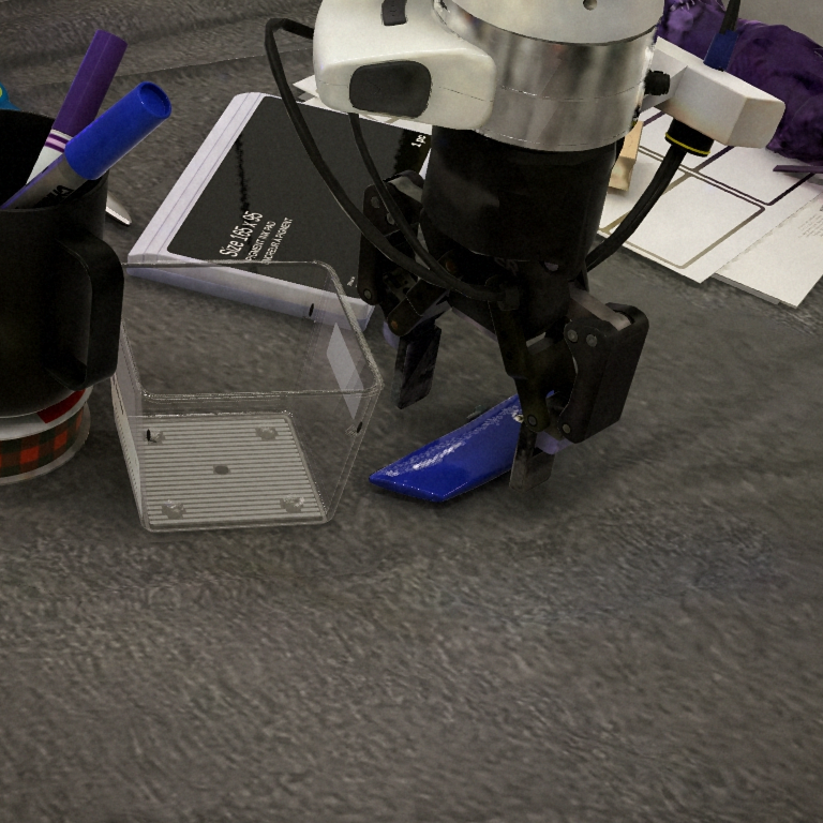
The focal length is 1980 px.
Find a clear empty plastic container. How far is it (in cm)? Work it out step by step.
Pixel: (278, 418)
Opposite edges: (112, 398), (384, 386)
Span in the image = √((384 - 112)² + (398 - 386)²) = 272 px
Physical span ≈ 11.8 cm
Distance = focal length × physical span / span in the image = 1980 × 11.8 / 272 = 85.9 cm
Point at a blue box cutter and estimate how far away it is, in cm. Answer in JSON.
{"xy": [465, 470], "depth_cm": 87.4}
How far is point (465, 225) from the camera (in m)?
0.788
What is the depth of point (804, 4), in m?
1.328
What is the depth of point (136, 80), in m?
1.142
